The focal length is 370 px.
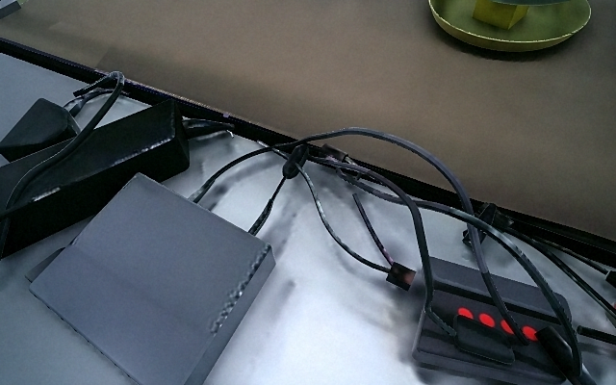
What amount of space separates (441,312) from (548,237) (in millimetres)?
129

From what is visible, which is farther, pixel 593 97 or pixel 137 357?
pixel 593 97

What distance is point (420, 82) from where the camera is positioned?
1.359ft

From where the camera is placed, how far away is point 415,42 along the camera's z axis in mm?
462

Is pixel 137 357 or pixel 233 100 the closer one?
pixel 137 357

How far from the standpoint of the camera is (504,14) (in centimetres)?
44.8

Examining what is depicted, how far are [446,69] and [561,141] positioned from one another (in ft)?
0.471

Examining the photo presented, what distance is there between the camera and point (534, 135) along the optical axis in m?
0.356

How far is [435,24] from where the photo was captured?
0.484 meters

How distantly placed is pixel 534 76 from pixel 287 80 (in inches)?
10.77

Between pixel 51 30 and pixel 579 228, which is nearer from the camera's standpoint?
pixel 579 228

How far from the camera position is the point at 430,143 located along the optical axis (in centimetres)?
35.7

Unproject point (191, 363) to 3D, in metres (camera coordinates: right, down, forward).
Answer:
(-0.073, 0.107, 0.234)

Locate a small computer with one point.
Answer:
[158, 289]

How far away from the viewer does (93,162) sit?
32.6 cm

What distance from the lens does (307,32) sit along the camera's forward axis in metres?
0.492

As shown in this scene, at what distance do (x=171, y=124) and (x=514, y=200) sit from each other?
12.25 inches

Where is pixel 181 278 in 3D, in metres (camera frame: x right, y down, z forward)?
(-0.092, 0.062, 0.270)
